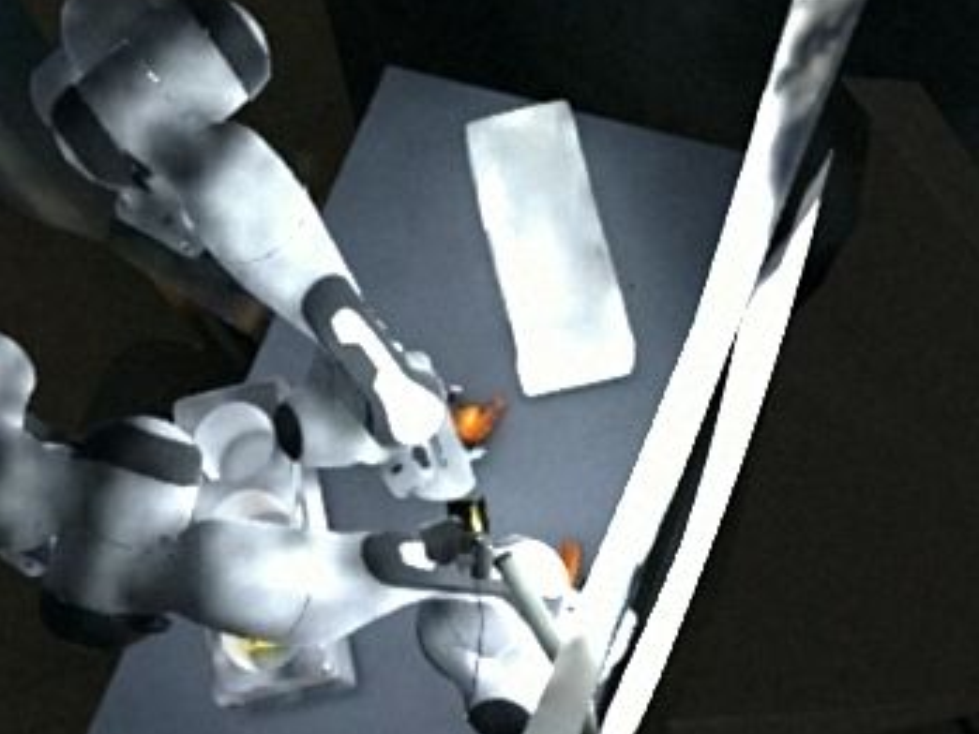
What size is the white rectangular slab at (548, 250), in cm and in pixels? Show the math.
Real span ~ 40.3 cm
Edges: (514, 112), (582, 385)
Span in the image = sqrt((582 - 514)**2 + (385 - 112)**2) = 281 px
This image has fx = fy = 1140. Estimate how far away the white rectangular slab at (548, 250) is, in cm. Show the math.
Depth = focal length * real span / span in the image = 1140 * 40.3 / 281 = 163.5 cm
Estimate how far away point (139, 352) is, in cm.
220.8
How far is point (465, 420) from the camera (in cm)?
152.0
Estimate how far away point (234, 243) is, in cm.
108.4
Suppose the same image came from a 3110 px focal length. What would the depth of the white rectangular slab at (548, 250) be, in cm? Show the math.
Depth = focal length * real span / span in the image = 3110 * 40.3 / 281 = 446.0 cm
